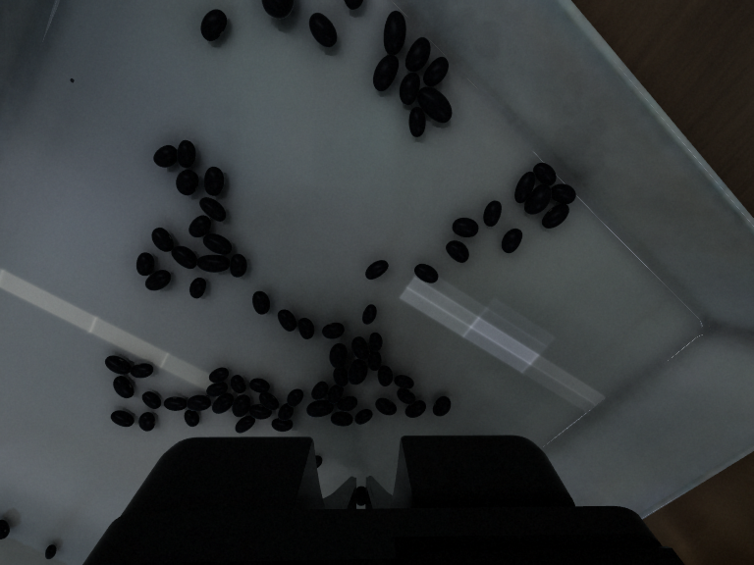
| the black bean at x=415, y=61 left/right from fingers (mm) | right: 18 |
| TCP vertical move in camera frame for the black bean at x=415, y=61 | up |
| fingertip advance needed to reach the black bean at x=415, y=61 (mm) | 5 |
